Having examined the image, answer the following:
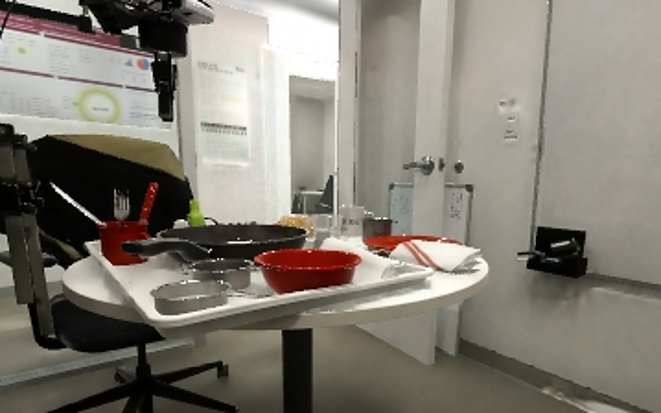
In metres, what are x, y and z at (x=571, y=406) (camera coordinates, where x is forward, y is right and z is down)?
(1.463, 1.020, 0.842)

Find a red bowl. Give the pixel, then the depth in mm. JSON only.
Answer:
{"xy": [288, 275], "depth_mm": 543}

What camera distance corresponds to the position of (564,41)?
1.540 meters

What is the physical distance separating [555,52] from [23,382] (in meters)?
2.623

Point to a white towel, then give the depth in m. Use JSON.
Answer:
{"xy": [431, 257], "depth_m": 0.777}

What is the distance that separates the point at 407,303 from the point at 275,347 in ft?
5.761

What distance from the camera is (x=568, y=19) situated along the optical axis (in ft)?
5.022

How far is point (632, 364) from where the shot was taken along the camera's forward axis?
130.2cm

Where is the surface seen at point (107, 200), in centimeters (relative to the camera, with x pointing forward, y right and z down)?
(165.2, -83.3, -0.4)

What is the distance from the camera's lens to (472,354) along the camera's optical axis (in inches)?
74.80

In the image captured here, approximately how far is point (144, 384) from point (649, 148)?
1.988 metres

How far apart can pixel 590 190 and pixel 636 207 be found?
0.172 meters

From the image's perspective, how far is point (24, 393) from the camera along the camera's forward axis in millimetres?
1750

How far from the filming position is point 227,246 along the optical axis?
2.440 ft

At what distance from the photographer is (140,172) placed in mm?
1748

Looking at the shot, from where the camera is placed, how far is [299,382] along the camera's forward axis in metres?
0.959
